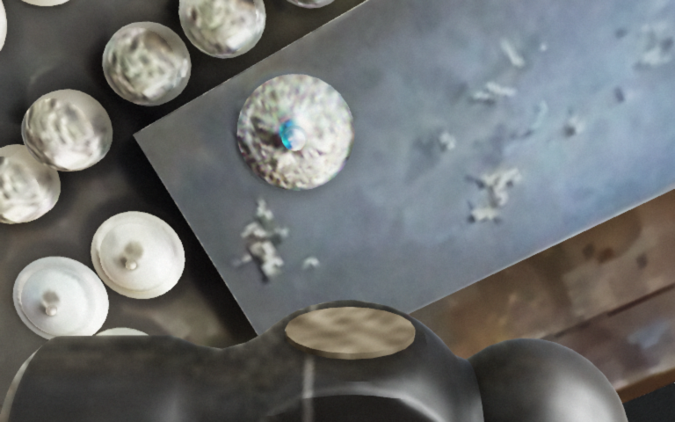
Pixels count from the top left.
Question: Okay, how far behind the ornate silver dome at pixel (300, 112) does the round lid at pixel (133, 241) sit? [metres] Number only.
Answer: 0.028

Question: How far does the surface at (438, 296) lie from the point of view of this shot? [metres] Number only.
Answer: 0.162

Question: depth from camera for the surface at (420, 20)
[metres] Number only.
Answer: 0.140

Question: Does the surface at (552, 352) fall at a range of less than 0.03 m from the camera?
Answer: No

